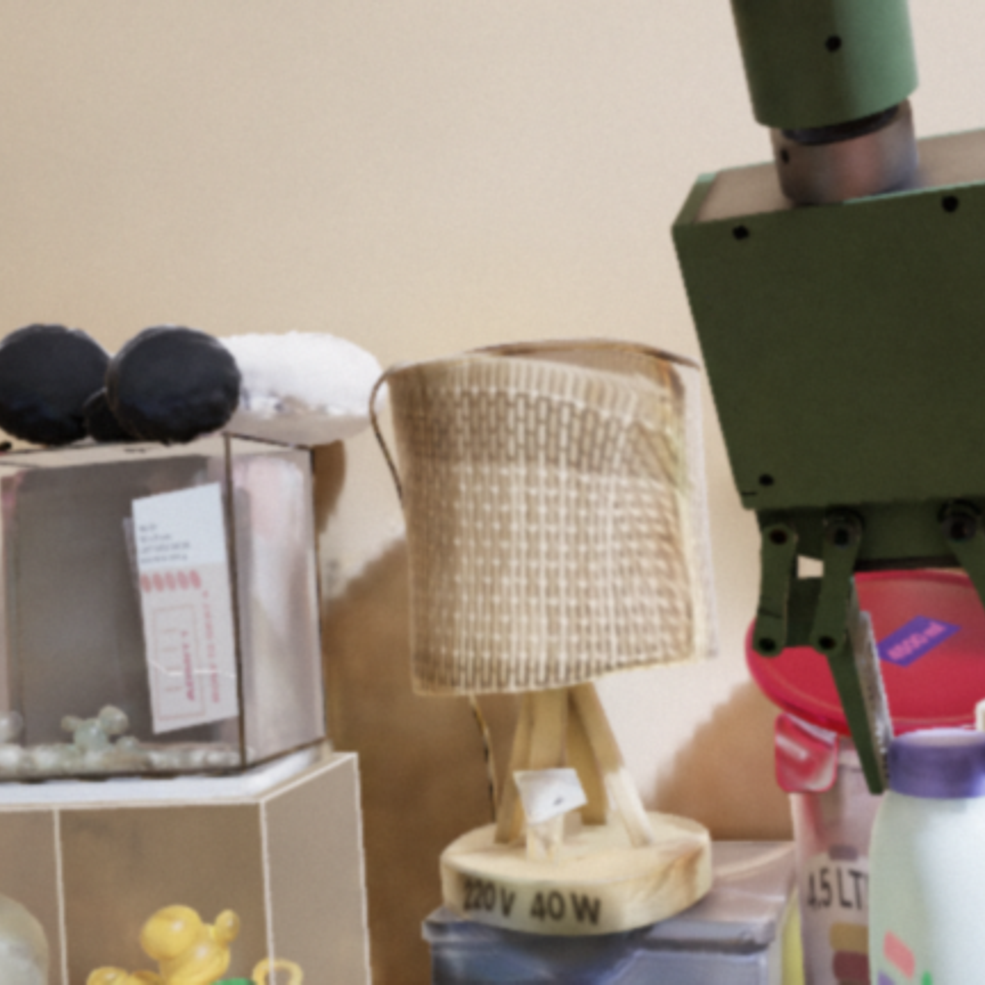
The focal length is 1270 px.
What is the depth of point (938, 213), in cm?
31.8
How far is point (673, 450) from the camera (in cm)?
59.9
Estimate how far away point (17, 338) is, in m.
0.654
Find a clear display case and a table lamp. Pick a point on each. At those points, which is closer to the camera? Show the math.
Clear display case: at (80, 650), depth ≈ 64.1 cm
Table lamp: at (511, 479), depth ≈ 57.0 cm
Compare the depths: 57.0 < 64.1
Answer: table lamp
